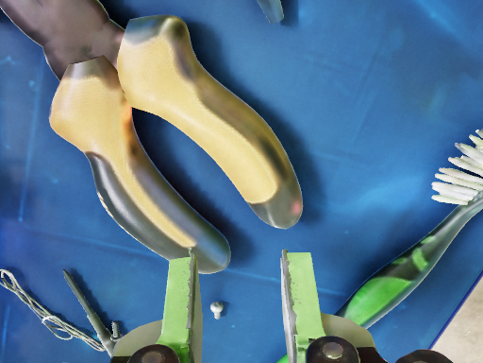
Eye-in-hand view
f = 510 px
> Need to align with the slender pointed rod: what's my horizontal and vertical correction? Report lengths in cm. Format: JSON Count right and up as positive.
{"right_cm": -6.4, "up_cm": -6.1}
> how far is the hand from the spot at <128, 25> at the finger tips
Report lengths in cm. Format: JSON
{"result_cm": 8.7}
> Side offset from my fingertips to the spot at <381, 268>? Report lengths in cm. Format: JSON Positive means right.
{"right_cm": 6.1}
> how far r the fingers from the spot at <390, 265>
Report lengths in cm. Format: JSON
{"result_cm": 8.8}
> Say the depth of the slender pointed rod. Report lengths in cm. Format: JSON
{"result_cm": 23.0}
